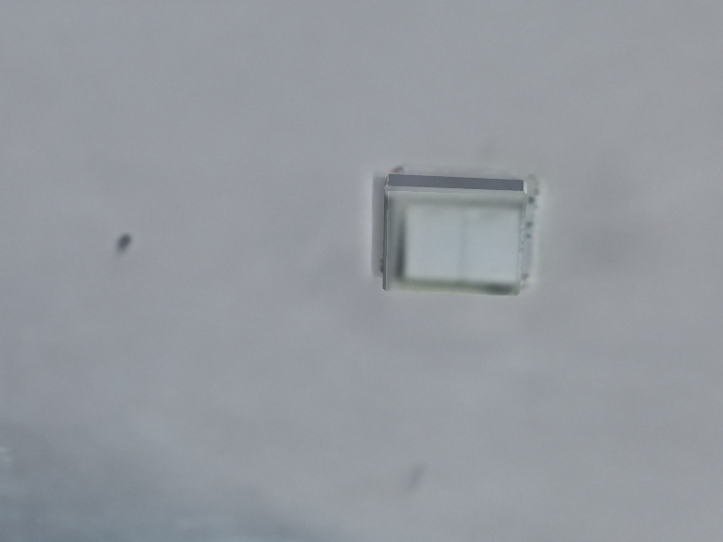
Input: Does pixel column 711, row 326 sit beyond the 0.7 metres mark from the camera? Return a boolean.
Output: true
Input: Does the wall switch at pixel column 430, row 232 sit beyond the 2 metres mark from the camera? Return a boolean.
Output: false
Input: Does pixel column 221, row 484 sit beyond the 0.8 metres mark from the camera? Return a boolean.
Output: true
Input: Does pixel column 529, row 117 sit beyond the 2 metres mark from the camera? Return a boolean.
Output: false
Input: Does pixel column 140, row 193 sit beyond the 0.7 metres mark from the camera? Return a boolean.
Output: true
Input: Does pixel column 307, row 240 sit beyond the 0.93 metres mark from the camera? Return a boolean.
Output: true
